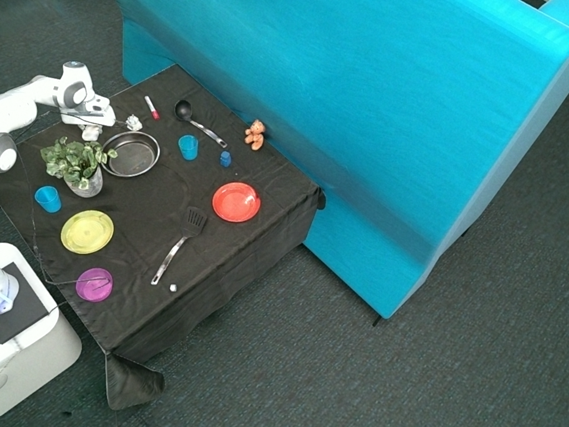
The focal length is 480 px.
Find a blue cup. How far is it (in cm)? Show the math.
Location: (186, 143)
Edges: (188, 135), (188, 159)
Size in pixels = 159 - 135 = 24 px
Actual size ≈ 9.7 cm
Distance = focal length · actual size / size in pixels = 480 · 9.7 / 24 = 194.0 cm
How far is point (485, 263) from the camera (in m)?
2.461
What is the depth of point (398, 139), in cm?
138.7
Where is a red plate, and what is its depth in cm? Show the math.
Location: (230, 197)
Edges: (212, 202), (259, 202)
Size in pixels = 259 - 212 = 47 px
Actual size ≈ 18.3 cm
Distance = focal length · actual size / size in pixels = 480 · 18.3 / 47 = 186.9 cm
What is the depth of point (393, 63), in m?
1.243
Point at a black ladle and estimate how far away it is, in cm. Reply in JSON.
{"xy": [184, 114], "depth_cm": 212.7}
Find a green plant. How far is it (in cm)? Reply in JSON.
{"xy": [78, 175], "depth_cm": 171.3}
